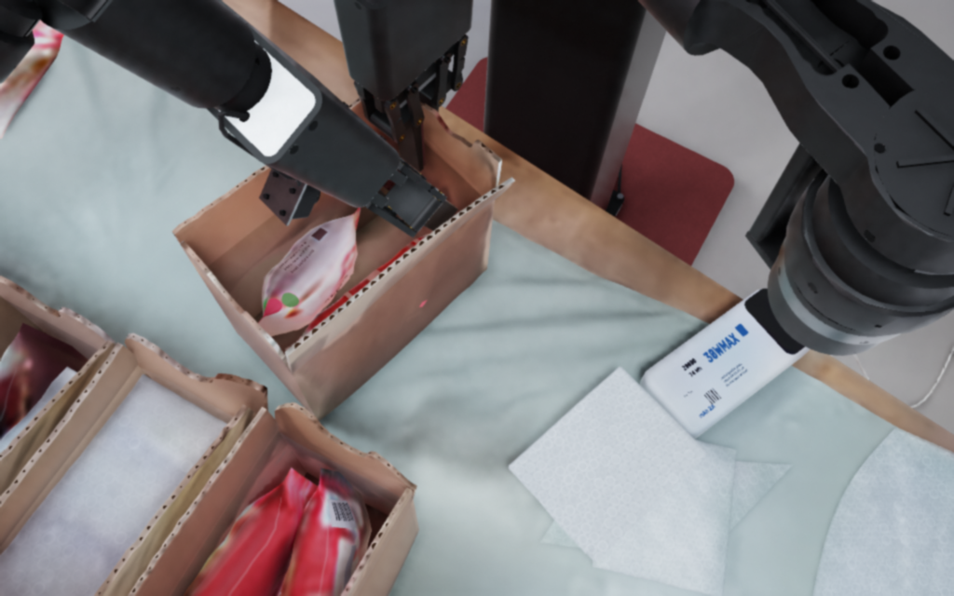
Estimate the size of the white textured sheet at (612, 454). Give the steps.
Real size ≈ 13.0 cm
Edge pixels: (550, 515), (662, 407)
Size in the image = √((662 - 550)² + (515 - 407)²) = 156 px
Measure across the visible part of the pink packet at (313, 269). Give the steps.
Real size ≈ 5.2 cm
Edge pixels: (290, 249), (337, 291)
Size in the image = √((337 - 290)² + (291 - 249)²) = 63 px
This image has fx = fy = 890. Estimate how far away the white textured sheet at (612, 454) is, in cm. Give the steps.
Depth = focal length × real size / size in the image = 890 × 13.0 / 156 = 74.2 cm
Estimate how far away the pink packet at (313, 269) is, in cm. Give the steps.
Depth = focal length × real size / size in the image = 890 × 5.2 / 63 = 73.5 cm
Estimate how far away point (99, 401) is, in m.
0.594
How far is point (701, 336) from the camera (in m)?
0.769
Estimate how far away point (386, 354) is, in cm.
75.9
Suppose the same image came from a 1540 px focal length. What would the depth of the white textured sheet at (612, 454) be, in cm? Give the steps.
Depth = focal length × real size / size in the image = 1540 × 13.0 / 156 = 128.3 cm
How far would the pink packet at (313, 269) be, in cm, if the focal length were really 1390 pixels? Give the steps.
Depth = focal length × real size / size in the image = 1390 × 5.2 / 63 = 114.7 cm
